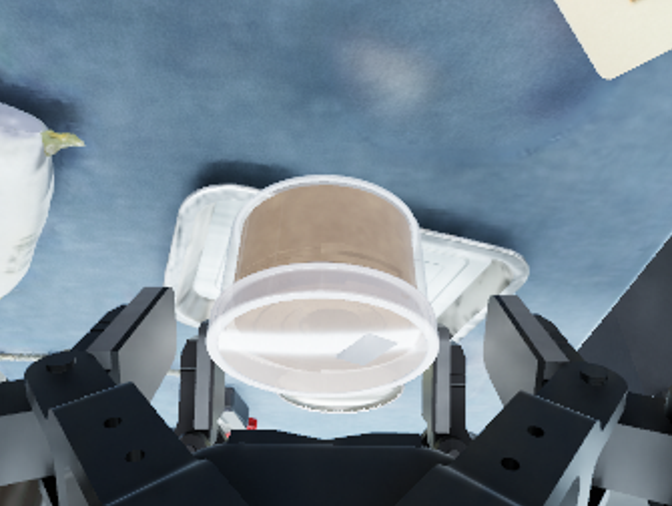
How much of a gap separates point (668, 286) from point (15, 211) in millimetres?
760

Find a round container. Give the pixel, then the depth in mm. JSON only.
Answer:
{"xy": [333, 302], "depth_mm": 167}

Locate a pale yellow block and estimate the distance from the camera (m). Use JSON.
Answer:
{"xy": [630, 13], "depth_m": 0.214}

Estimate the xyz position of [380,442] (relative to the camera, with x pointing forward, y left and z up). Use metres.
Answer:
(0.089, -0.007, -0.029)

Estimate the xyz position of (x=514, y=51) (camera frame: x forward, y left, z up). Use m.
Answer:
(0.263, -0.091, 0.106)

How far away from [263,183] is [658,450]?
28.1cm

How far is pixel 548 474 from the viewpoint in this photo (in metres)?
0.07

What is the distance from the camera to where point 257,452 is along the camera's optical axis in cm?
8.5

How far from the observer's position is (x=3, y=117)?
27.8 cm

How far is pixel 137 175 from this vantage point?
34.1 cm

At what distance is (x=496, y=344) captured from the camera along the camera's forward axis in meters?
0.14

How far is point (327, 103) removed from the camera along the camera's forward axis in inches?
11.50

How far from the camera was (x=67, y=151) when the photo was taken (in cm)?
32.5

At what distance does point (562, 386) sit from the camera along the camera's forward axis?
0.332ft

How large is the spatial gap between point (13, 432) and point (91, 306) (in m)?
0.41

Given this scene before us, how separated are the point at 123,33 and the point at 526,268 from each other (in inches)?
11.74
